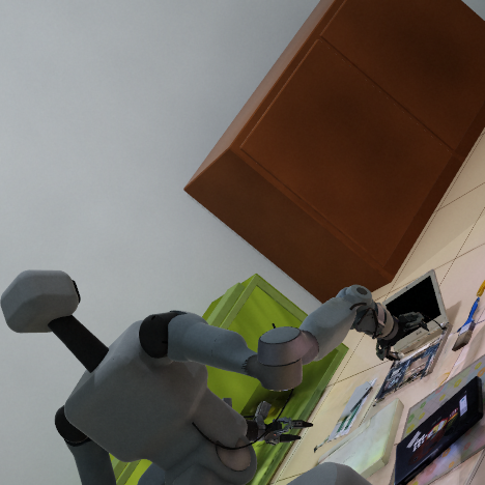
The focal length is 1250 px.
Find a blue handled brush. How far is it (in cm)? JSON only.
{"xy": [459, 344], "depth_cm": 340.8}
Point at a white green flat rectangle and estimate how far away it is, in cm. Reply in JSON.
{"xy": [350, 419], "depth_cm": 377.7}
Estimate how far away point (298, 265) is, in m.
4.644
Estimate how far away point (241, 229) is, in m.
4.657
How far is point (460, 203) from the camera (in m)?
4.332
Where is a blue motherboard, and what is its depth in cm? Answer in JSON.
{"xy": [393, 375], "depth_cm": 367.4}
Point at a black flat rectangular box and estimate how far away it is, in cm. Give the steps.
Position in the image: (427, 448)
Endpoints: (394, 470), (481, 394)
Size in the image = √((481 - 394)² + (470 - 394)²) = 116 px
Actual size ≈ 30.2 cm
Distance = focal length · actual size / size in the image = 1250 · 30.2 / 116 = 325.4 cm
